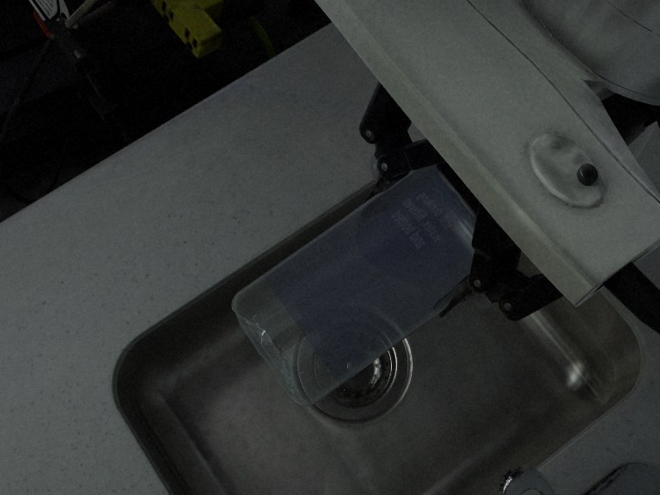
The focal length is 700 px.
Taking depth into account, the spot at (x=205, y=111) and the clear water bottle at (x=295, y=316) are 0.33 m apart.
The range from the camera to the clear water bottle at (x=295, y=316) is 0.34 m.
Along the camera's viewing axis, the spot at (x=427, y=23) is 0.22 m out.
Taking depth into account, the spot at (x=427, y=23) and the spot at (x=426, y=72) are 0.02 m apart.
As the crow flies, the spot at (x=430, y=468) to the spot at (x=367, y=24) is 0.55 m.
The camera is separated from the spot at (x=277, y=154) by 0.61 m.
The straight-line distance between the spot at (x=277, y=154) and the spot at (x=70, y=392) is 0.26 m.
By my estimate, the spot at (x=70, y=392) is 0.55 m from the camera.
